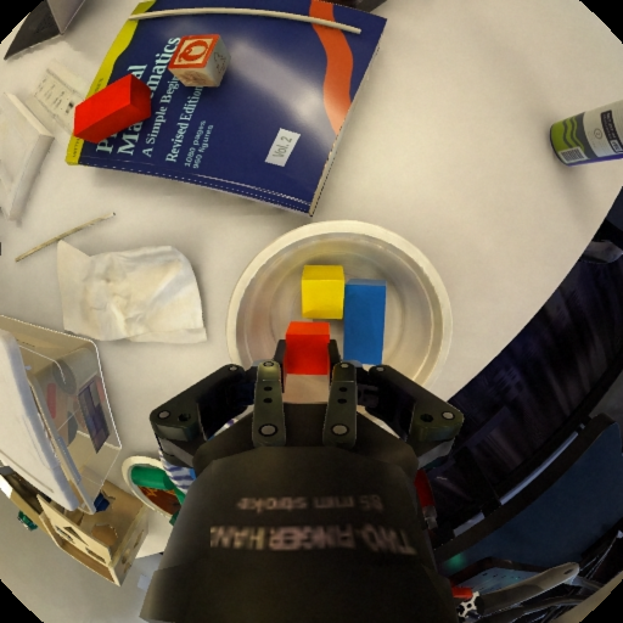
### Please estimate how far the yellow block at column 327, row 302 lies ahead of the gripper tips along its pointing axis.
13 mm

### the white napkin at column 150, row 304 relative to the jaws, all three axes please
left by 146 mm, up by 22 mm and forward by 46 mm

### to reach the blue block at column 366, row 307 the gripper should move how much each direction in its frame
right by 42 mm, up by 30 mm and forward by 11 mm

